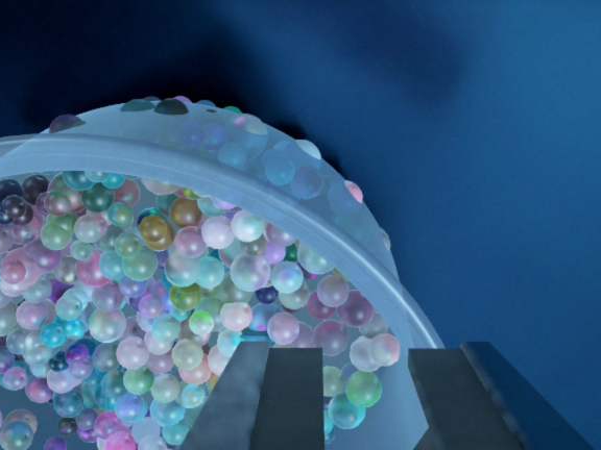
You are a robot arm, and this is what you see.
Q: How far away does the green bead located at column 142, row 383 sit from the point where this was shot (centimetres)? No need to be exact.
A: about 22 cm
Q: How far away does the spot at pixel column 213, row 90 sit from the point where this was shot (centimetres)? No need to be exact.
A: about 19 cm
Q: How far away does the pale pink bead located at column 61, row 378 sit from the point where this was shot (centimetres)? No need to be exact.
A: about 22 cm
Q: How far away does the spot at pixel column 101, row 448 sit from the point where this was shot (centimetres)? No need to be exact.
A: about 23 cm
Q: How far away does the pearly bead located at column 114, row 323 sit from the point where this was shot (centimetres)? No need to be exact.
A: about 21 cm
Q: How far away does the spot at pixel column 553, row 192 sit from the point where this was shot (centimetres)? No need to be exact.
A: about 20 cm
